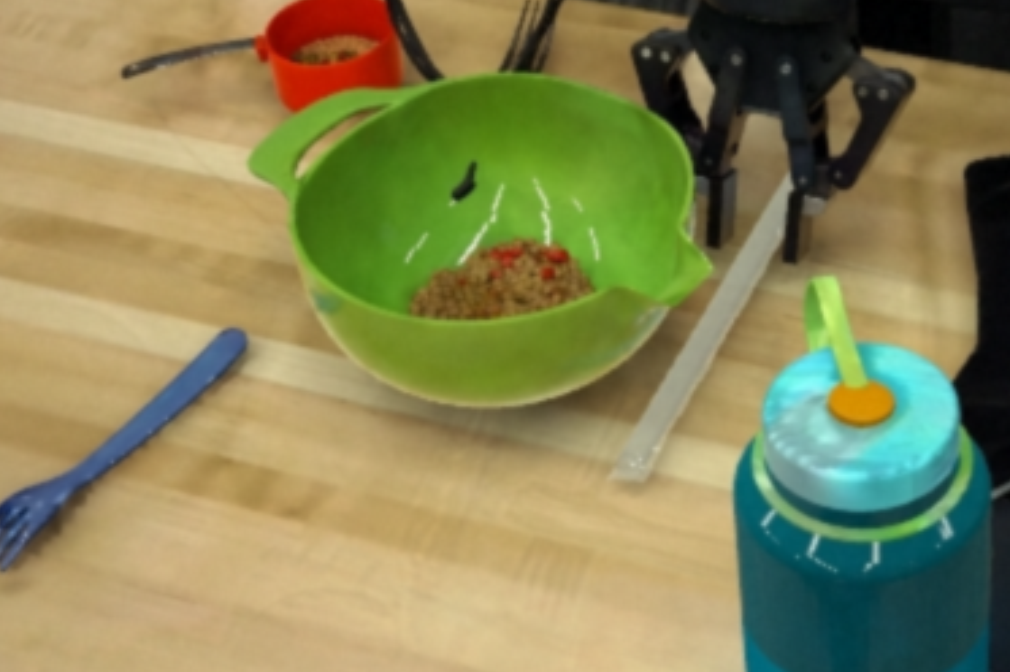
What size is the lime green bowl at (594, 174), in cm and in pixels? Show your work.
True size ≈ 19.1 cm
Opposite edges: (301, 274), (695, 193)
Size in pixels = √((695 − 301)² + (274 − 193)²) = 402 px
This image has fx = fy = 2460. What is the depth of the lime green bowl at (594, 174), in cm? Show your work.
Depth = focal length × true size ÷ size in pixels = 2460 × 19.1 ÷ 402 = 116.9 cm
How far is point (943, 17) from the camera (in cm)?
173.7
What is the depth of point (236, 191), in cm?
129.7
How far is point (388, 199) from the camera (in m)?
1.212
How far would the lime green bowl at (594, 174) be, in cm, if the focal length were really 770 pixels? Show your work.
Depth = focal length × true size ÷ size in pixels = 770 × 19.1 ÷ 402 = 36.6 cm
